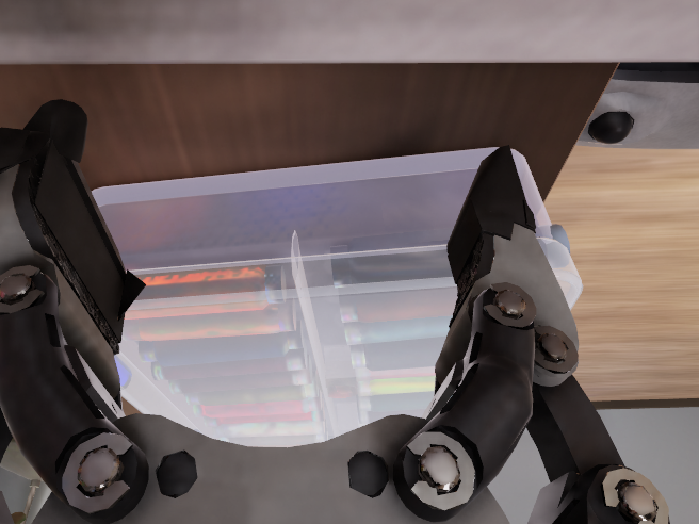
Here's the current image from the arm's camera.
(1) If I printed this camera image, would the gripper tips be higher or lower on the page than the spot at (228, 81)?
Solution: The gripper tips are lower in the camera image.
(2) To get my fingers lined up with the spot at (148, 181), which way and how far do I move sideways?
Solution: For the spot at (148, 181): 50 mm to the left.
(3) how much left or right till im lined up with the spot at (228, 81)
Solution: Maybe 17 mm to the left.
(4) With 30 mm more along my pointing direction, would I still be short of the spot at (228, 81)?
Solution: no
